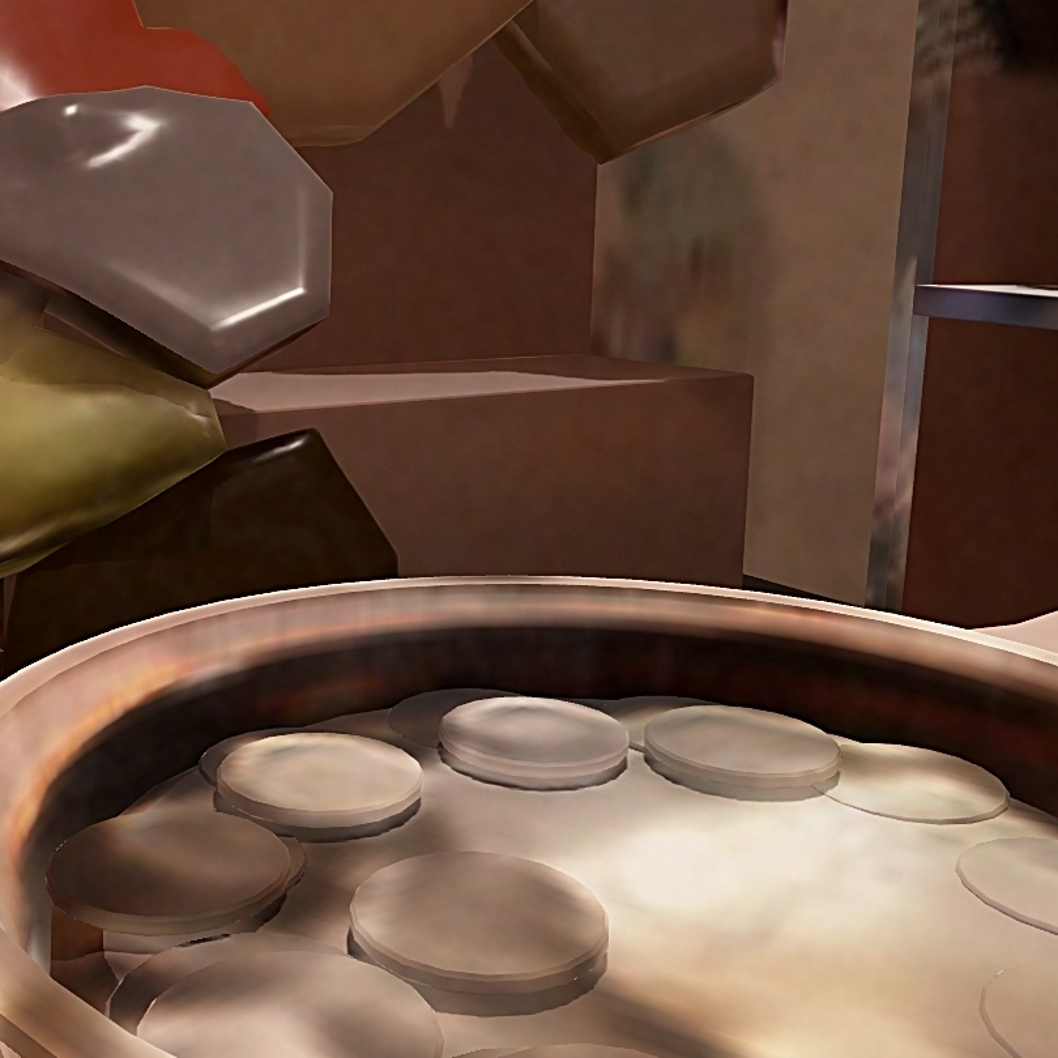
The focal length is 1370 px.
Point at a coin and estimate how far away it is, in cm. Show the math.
Position in the image: (459, 920)
Edge pixels: (350, 924), (608, 924)
Size in the image = 608 - 350 = 258 px
Real size ~ 2.4 cm
Distance = focal length * real size / size in the image = 1370 * 2.4 / 258 = 12.7 cm
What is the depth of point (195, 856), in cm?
14.1
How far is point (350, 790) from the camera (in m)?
0.159
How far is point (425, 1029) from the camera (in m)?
0.111
